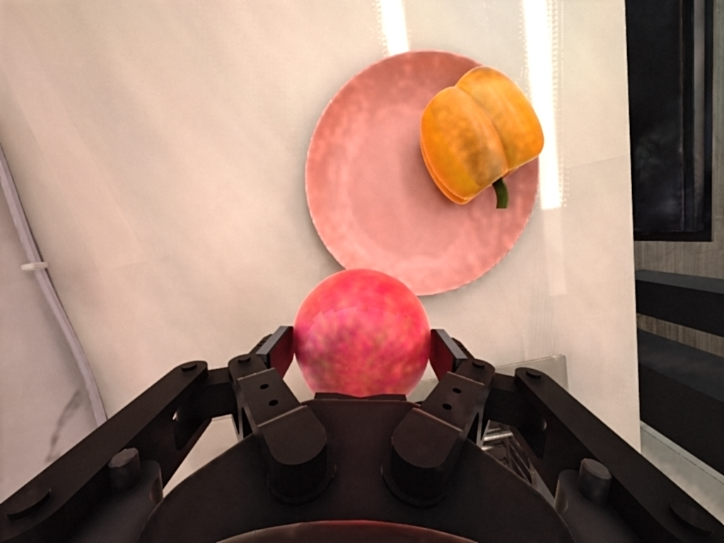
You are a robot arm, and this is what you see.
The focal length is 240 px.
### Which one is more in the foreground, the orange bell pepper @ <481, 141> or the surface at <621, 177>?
the orange bell pepper @ <481, 141>

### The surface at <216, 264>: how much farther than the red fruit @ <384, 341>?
12.9 cm

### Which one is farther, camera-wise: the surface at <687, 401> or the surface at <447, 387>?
the surface at <687, 401>

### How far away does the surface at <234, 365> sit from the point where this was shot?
9.5 cm

